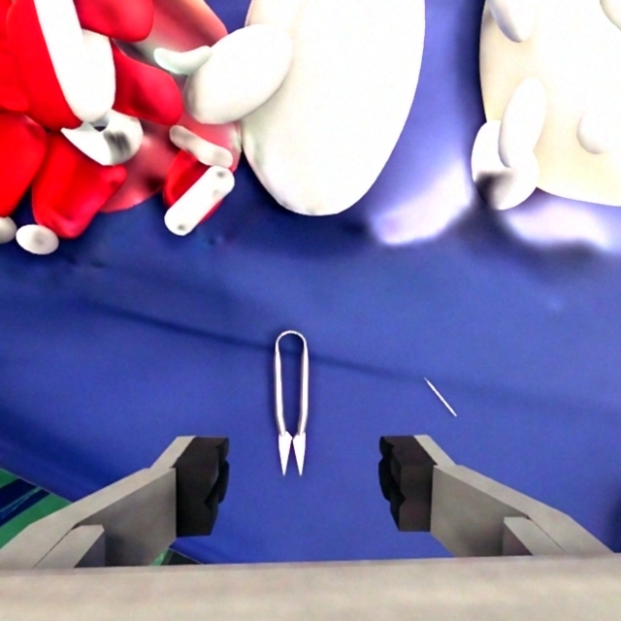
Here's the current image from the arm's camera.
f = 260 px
### Which is nearest the camera out of the silver thread snips at pixel (x=299, y=441) and the white plush toy at pixel (x=349, y=81)?
white plush toy

### Need to know the nearer one: the surface at (x=92, y=399) or the surface at (x=198, y=511).
surface at (x=198, y=511)

### How far does the camera sit from the surface at (x=280, y=484) in cm? Just the number.
17

### Say the depth of the surface at (x=245, y=288). Give it in cm. Just the number.
17

### Estimate the distance from the camera to the surface at (x=341, y=525). Give it in cm. Just the number.
18

